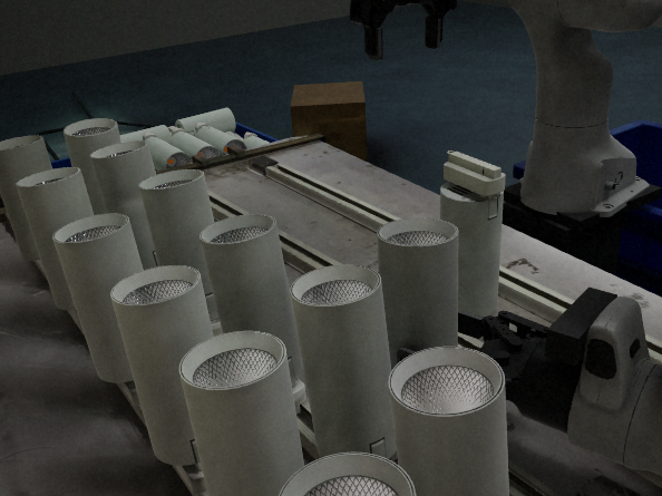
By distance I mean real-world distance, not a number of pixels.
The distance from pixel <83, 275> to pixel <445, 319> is 35 cm.
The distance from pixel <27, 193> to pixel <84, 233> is 14 cm.
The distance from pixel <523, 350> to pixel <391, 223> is 17 cm.
